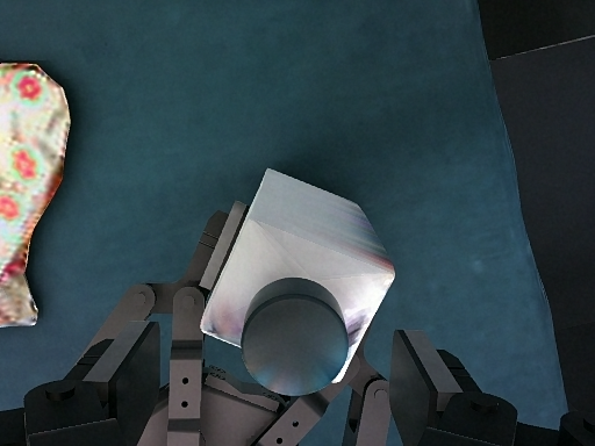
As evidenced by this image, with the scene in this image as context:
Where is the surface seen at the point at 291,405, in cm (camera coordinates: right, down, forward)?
(-0.3, 7.2, 23.3)

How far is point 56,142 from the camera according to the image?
333mm

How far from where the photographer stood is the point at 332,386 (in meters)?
0.239

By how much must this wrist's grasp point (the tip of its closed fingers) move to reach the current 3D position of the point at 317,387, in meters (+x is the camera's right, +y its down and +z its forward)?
(0.011, 0.013, 0.023)

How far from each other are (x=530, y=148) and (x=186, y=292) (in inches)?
32.54

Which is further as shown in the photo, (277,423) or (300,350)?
(277,423)

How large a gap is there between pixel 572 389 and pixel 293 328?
0.574m

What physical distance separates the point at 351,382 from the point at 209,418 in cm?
5.9

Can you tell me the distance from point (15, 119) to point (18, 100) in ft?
0.036

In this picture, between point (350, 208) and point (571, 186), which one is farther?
point (571, 186)

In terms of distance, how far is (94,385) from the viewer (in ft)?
0.372

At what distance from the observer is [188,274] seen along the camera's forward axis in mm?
240

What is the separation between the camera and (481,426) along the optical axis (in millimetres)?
101

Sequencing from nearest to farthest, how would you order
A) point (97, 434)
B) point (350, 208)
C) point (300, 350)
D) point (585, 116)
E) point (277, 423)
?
1. point (97, 434)
2. point (300, 350)
3. point (277, 423)
4. point (350, 208)
5. point (585, 116)

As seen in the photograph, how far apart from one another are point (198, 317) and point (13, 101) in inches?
6.98

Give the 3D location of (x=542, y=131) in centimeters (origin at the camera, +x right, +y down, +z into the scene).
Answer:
(38.6, -14.4, 93.2)

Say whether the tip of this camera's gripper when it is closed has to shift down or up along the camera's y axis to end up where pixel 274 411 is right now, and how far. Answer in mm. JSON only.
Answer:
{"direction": "down", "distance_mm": 40}

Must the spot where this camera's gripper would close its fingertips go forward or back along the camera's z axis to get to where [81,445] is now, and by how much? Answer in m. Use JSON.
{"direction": "back", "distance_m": 0.069}

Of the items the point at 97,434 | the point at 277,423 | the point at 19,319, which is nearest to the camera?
the point at 97,434

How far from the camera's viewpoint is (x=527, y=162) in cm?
93.9

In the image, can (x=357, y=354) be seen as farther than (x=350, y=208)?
No

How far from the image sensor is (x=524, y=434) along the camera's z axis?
0.108m

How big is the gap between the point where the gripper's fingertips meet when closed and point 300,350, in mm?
22

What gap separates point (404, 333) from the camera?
5.70 inches

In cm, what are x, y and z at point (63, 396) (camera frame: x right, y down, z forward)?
(-4.1, 3.0, 10.3)

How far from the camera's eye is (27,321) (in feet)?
1.183

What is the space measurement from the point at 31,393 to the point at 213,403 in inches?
5.38
